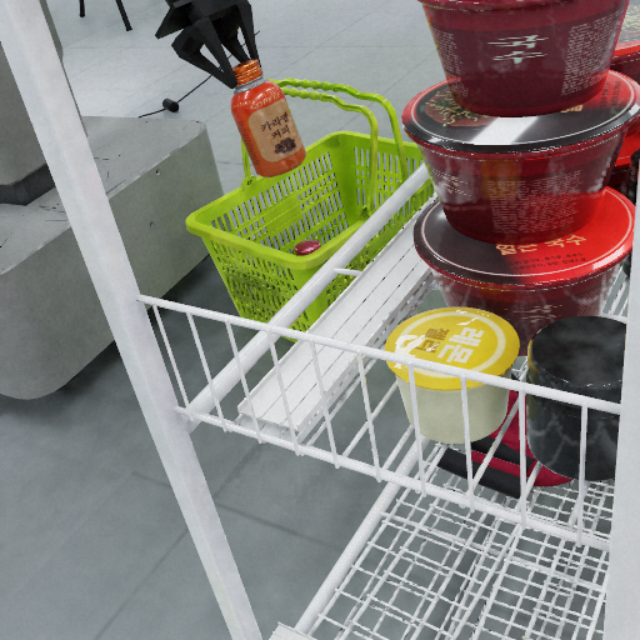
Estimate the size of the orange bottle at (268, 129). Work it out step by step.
Real span ≈ 11.0 cm
Opposite edges: (248, 82), (286, 172)
Apparent span = √((286 − 248)² + (172 − 82)²) = 98 px
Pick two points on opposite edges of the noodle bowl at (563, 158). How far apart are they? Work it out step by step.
Real span ≈ 9.8 cm
Opposite edges: (426, 166), (619, 153)
Apparent span = √((619 − 426)² + (166 − 153)²) = 193 px
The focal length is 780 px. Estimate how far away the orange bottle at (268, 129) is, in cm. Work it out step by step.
Depth = focal length × real span ÷ apparent span = 780 × 11.0 ÷ 98 = 87.6 cm
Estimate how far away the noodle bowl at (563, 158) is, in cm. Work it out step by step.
Depth = focal length × real span ÷ apparent span = 780 × 9.8 ÷ 193 = 39.6 cm
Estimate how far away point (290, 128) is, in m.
0.917
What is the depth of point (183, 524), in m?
0.895
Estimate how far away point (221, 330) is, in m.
1.205
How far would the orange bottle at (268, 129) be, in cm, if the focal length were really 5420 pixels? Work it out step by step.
Depth = focal length × real span ÷ apparent span = 5420 × 11.0 ÷ 98 = 608.4 cm
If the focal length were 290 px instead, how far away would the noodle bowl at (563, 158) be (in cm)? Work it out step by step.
Depth = focal length × real span ÷ apparent span = 290 × 9.8 ÷ 193 = 14.7 cm
